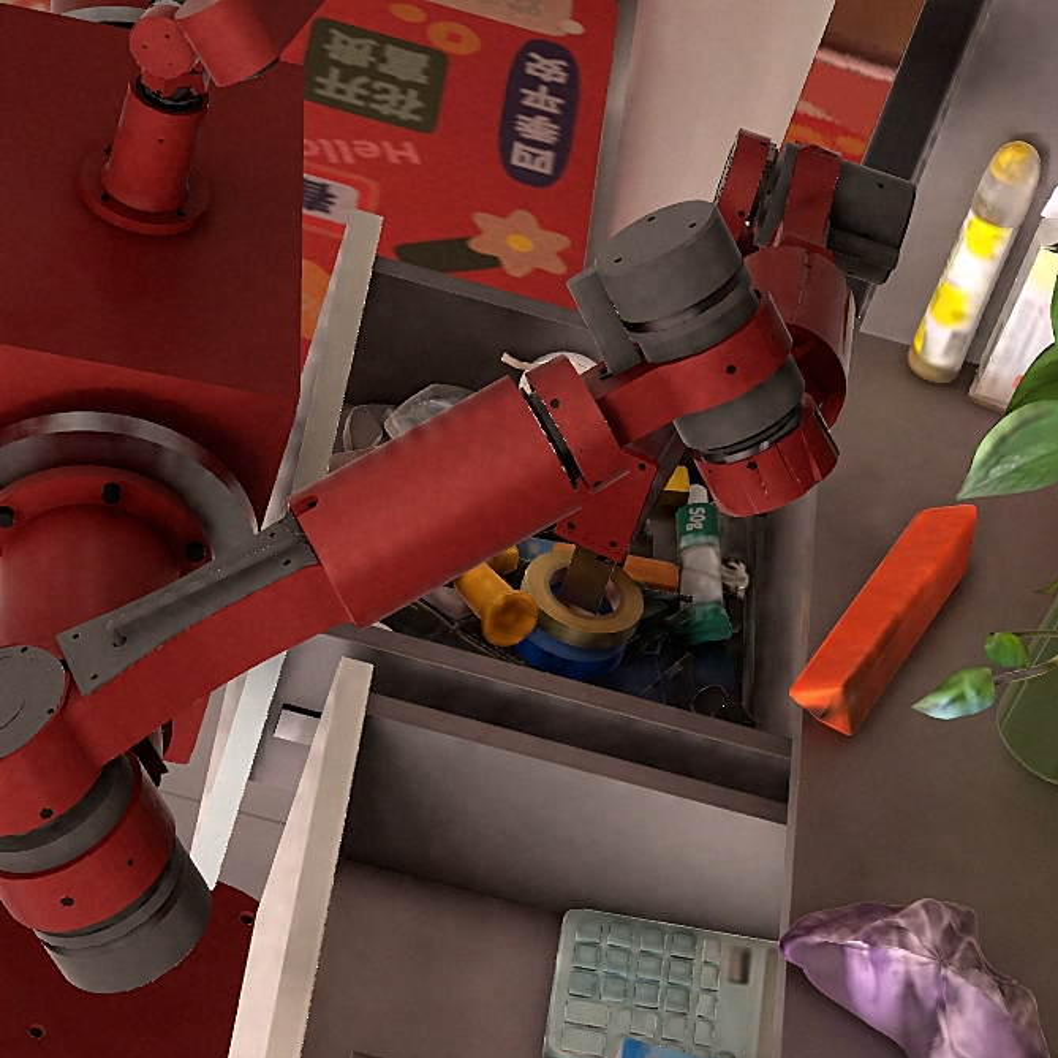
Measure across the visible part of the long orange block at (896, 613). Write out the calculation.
True size ≈ 4.3 cm
Edge pixels: (862, 589), (923, 632)
Size in the image = √((923 − 862)² + (632 − 589)²) = 75 px
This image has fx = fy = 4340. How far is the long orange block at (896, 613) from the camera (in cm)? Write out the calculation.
Distance from the camera = focal length × true size / size in the image = 4340 × 4.3 / 75 = 248.8 cm
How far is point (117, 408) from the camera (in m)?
2.256
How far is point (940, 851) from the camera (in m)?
2.346
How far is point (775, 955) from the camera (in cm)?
240.6
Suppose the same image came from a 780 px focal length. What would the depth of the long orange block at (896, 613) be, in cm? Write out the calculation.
Distance from the camera = focal length × true size / size in the image = 780 × 4.3 / 75 = 44.7 cm
